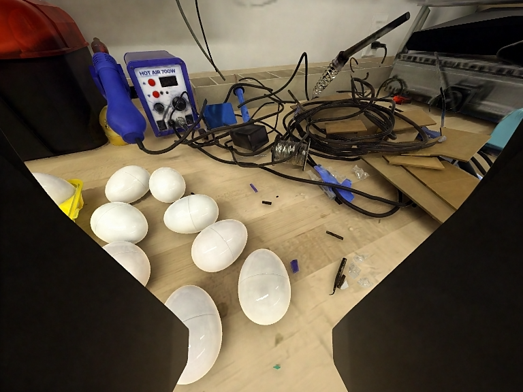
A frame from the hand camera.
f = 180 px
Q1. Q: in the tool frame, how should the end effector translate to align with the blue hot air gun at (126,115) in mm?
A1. Left 224 mm, then up 217 mm.

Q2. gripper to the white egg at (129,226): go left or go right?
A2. Left.

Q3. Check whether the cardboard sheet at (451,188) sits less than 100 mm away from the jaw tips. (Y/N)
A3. N.

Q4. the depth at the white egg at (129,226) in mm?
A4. 190 mm.

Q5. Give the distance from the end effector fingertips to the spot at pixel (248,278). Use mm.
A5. 78 mm.

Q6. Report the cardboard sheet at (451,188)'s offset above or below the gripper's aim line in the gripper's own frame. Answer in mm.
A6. Up 85 mm.

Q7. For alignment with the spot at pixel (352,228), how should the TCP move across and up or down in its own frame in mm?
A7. Right 116 mm, then up 35 mm.

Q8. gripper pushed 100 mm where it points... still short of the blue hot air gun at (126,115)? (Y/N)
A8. Y.

